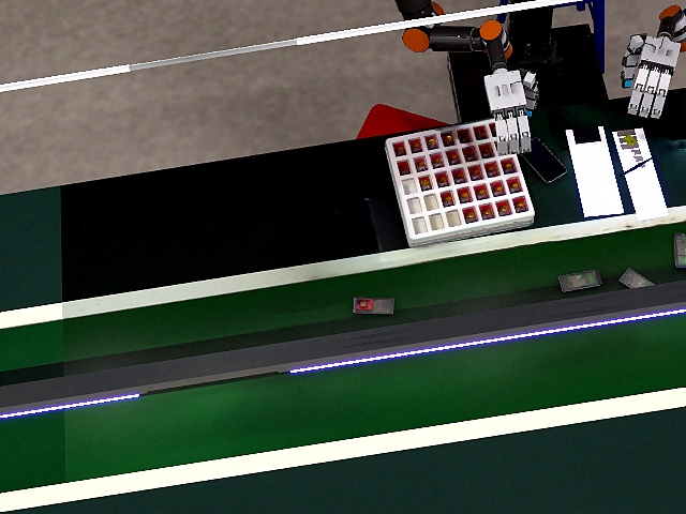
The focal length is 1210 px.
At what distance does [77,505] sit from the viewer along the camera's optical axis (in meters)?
3.203

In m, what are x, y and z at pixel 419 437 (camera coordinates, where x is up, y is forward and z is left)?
(-0.481, 3.217, -0.204)

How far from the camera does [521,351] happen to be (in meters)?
3.321

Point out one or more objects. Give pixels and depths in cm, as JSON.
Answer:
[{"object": "white sheet", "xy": [595, 165], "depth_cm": 359.0}, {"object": "black smartphone", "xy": [543, 165], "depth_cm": 359.5}, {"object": "white conveyor side rail", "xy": [337, 267], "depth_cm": 349.4}]

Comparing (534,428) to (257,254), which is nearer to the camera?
(534,428)

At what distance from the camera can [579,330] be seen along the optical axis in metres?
3.338

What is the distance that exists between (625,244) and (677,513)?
0.794 metres

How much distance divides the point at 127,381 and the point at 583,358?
1611 millimetres

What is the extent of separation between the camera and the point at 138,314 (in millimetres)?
3479

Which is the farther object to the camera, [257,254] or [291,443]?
[257,254]

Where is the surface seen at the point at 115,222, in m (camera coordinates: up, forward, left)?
(0.105, 3.636, 0.685)

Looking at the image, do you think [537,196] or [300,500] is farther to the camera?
[537,196]

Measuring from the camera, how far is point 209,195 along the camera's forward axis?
3.655 meters

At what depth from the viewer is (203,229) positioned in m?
3.597

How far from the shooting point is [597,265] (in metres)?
3.433

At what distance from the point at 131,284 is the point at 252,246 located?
1.210 ft

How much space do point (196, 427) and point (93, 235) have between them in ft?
2.347

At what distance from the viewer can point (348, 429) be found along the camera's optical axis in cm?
325.0
